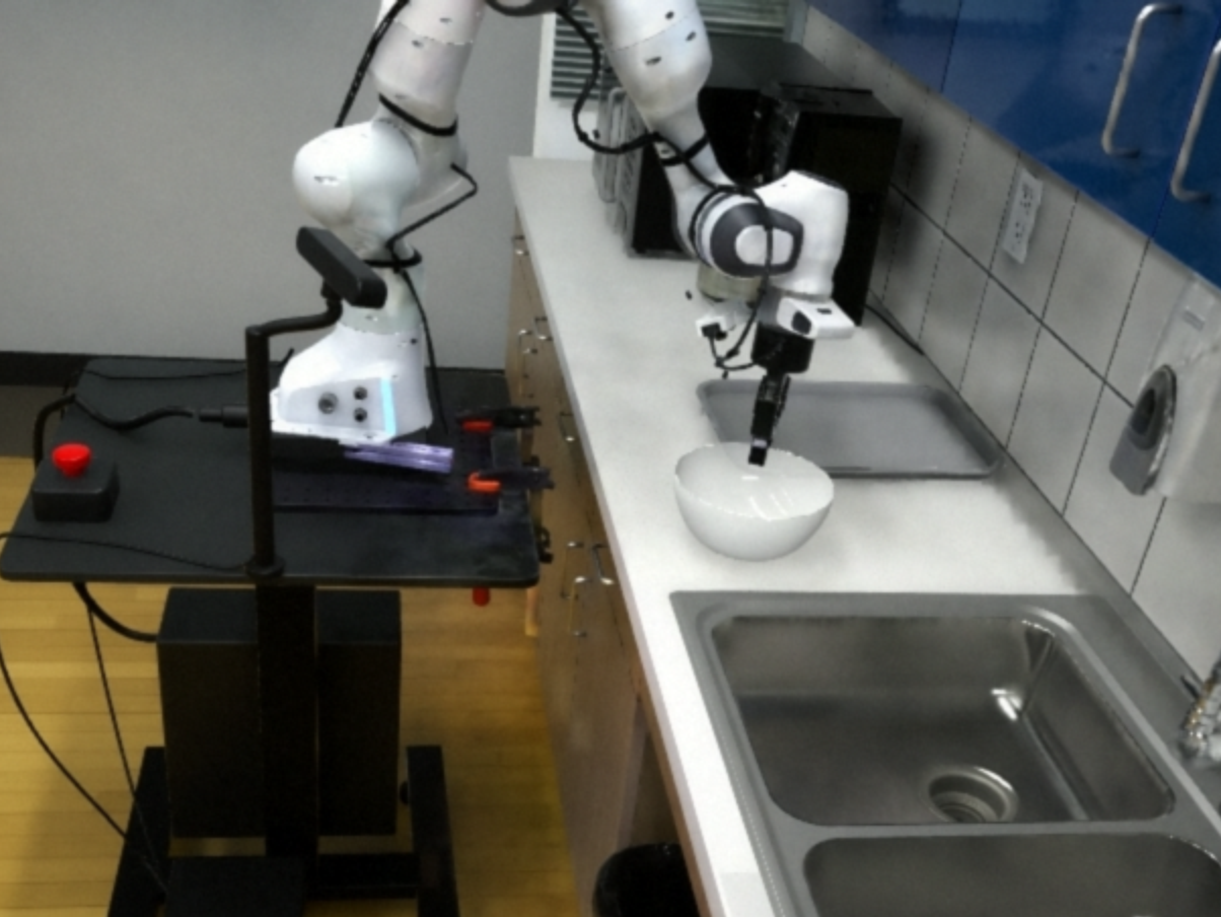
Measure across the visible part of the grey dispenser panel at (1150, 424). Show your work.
True size ~ 14.2 cm
Endpoints: (1125, 488), (1174, 367)
Size in pixels = sqrt((1174 - 1125)**2 + (488 - 367)**2) = 131 px
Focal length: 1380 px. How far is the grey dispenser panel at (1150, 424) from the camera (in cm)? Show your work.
Depth = focal length * true size / size in pixels = 1380 * 14.2 / 131 = 149.6 cm
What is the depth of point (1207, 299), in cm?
141.4
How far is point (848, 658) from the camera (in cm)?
164.7
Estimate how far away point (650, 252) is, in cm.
269.0
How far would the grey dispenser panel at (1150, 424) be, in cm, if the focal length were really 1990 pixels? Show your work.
Depth = focal length * true size / size in pixels = 1990 * 14.2 / 131 = 215.7 cm
